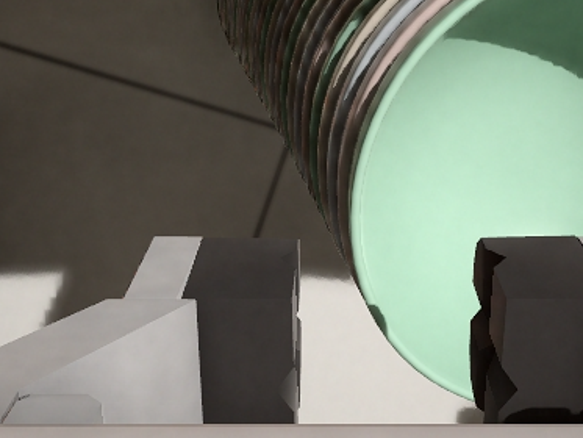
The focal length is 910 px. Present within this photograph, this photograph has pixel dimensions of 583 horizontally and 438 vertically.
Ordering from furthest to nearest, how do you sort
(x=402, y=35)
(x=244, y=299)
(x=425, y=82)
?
(x=425, y=82) > (x=402, y=35) > (x=244, y=299)

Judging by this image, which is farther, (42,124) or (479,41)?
(42,124)

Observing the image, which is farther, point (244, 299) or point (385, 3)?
point (385, 3)

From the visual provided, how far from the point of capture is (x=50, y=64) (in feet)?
1.207

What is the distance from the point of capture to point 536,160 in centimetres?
16.6

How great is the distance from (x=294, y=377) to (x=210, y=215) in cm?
31.6

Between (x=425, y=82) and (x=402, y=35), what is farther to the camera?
(x=425, y=82)

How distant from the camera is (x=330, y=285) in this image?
0.420 m

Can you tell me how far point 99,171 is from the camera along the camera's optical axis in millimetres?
386

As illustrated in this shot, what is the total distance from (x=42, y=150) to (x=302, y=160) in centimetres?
22.9

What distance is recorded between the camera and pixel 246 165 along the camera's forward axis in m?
0.395

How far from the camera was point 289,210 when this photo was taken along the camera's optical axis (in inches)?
15.94

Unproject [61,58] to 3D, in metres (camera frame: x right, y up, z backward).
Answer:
(-0.091, 0.064, -0.368)

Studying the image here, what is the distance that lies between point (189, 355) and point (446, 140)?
93 millimetres

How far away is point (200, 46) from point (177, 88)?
0.066ft

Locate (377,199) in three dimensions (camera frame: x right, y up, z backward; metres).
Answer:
(0.014, 0.003, -0.150)

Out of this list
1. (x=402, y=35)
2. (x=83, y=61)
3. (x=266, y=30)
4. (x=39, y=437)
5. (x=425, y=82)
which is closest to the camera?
(x=39, y=437)

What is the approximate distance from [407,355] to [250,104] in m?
0.258

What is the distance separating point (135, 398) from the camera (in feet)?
0.238

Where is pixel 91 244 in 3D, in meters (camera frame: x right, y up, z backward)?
(-0.085, -0.011, -0.396)

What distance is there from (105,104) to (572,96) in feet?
0.823

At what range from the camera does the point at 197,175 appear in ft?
1.289

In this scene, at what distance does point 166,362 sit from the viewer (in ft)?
0.247
